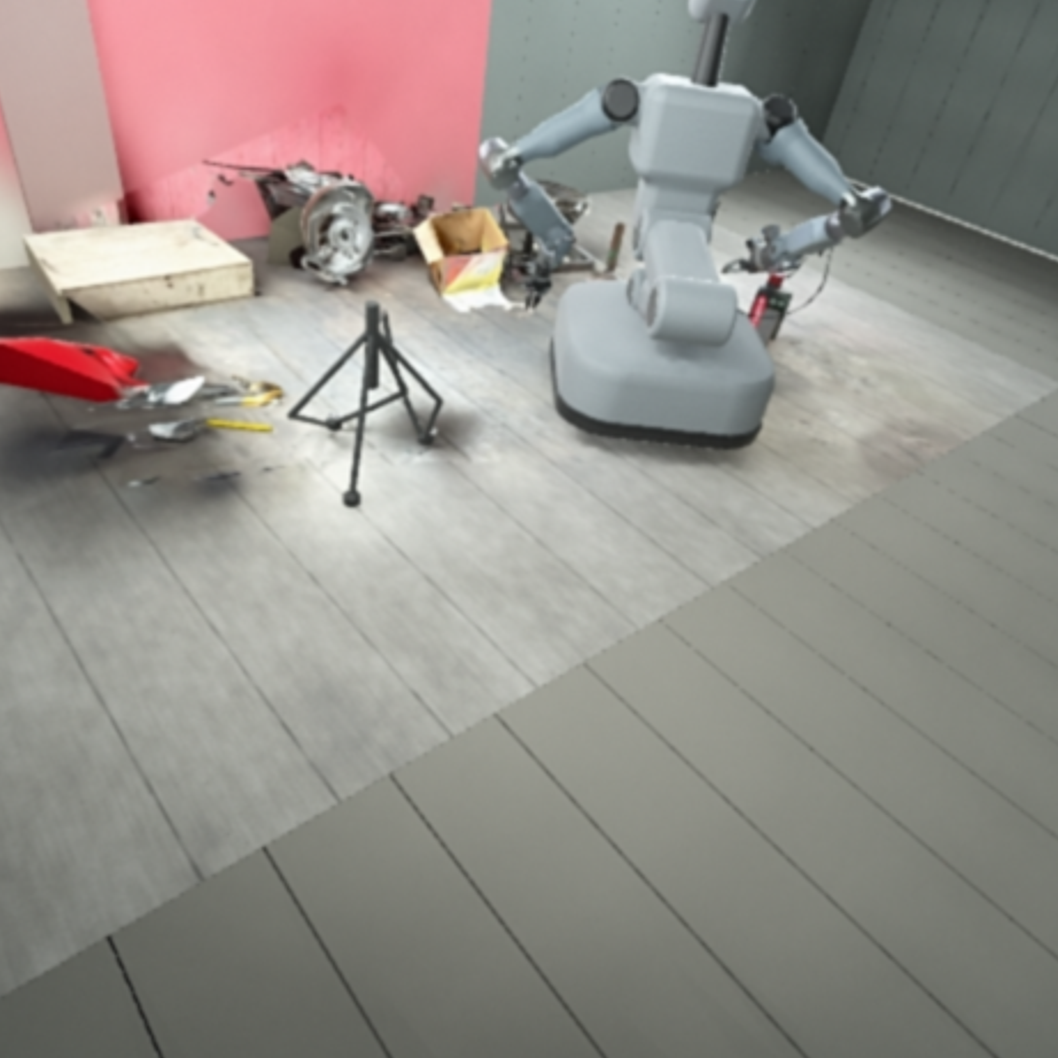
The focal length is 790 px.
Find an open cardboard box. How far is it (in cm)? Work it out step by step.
Location: (483, 244)
Edges: (455, 211), (478, 307)
Span in the image = √((478 − 455)² + (307 − 211)²) = 99 px
True span ≈ 33.2 cm
Depth = focal length × true span / span in the image = 790 × 33.2 / 99 = 264.9 cm
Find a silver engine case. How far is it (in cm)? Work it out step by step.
Location: (345, 228)
Edges: (301, 266), (369, 206)
Span in the image = √((369 − 301)² + (266 − 206)²) = 91 px
True span ≈ 31.0 cm
Depth = focal length × true span / span in the image = 790 × 31.0 / 91 = 269.1 cm
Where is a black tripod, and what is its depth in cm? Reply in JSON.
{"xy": [372, 356], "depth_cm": 179.6}
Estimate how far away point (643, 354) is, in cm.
201.8
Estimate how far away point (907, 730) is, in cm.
154.7
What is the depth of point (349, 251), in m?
2.62
